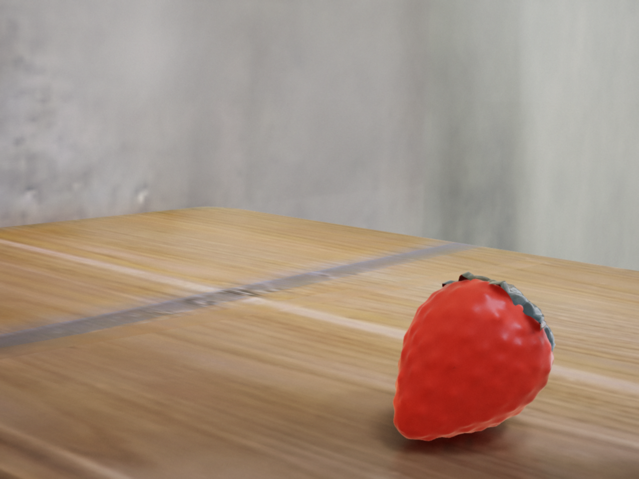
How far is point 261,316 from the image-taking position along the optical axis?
0.419m

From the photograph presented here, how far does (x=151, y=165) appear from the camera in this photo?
709 millimetres

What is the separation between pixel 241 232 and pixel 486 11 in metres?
0.518

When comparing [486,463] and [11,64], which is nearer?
[486,463]

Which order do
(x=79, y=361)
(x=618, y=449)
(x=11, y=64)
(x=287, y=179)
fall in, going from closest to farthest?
(x=618, y=449), (x=79, y=361), (x=11, y=64), (x=287, y=179)

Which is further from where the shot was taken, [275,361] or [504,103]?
[504,103]

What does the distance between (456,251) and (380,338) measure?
218 mm

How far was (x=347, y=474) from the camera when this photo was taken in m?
0.257

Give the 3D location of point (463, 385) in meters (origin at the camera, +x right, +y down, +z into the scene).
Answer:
(0.039, 0.040, 0.272)

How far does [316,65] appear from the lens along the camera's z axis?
2.751 ft

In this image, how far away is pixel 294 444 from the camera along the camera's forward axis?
0.276 metres

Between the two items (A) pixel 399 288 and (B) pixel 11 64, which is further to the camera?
(B) pixel 11 64

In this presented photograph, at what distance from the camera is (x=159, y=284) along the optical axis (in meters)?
0.475

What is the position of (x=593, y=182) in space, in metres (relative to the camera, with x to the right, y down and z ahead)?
(0.356, -0.074, 1.302)

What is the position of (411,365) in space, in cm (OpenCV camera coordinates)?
(2.6, 3.5, 27.8)

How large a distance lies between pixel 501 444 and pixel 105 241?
35.6 cm

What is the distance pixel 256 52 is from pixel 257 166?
8.9cm

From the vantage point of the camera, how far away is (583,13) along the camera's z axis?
122.2 cm

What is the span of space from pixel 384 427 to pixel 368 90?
636 millimetres

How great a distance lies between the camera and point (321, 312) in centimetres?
43.1

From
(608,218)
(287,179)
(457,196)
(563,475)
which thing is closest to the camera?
(563,475)

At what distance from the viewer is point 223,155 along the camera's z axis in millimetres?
764

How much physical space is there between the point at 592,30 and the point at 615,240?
0.302 meters
